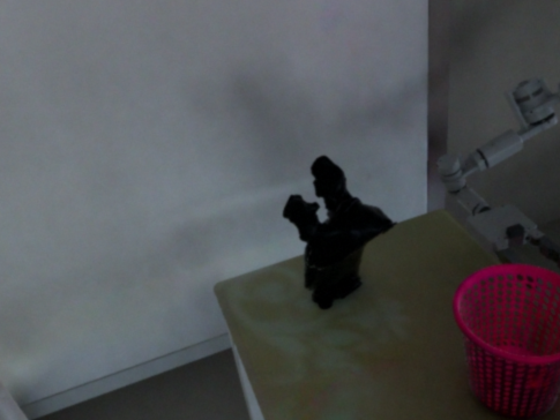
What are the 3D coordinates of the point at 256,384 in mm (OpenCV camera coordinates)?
(-56, 428, 1493)

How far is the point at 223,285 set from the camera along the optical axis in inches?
71.09

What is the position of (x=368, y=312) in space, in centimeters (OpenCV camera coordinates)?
(24.2, 27.8, 163.7)

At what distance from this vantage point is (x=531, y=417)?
4.268ft

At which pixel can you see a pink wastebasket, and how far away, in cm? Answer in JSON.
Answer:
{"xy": [514, 374], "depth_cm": 119.9}

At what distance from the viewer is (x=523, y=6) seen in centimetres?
227.0

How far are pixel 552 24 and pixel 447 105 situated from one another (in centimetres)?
56.2

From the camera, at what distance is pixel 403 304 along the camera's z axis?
1.64 metres

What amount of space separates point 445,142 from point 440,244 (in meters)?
0.73

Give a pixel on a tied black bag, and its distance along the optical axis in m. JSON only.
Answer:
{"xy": [329, 248], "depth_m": 1.494}

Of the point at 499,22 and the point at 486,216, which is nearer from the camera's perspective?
the point at 486,216

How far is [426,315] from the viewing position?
1598mm

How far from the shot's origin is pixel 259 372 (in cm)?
152.4

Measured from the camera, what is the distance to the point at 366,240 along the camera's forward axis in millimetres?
1476

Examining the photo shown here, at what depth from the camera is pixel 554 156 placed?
2.76 m

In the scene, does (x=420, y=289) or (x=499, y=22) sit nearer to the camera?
(x=420, y=289)

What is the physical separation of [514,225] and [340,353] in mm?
582

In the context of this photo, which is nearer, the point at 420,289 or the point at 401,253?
the point at 420,289

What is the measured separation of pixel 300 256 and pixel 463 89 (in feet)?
3.48
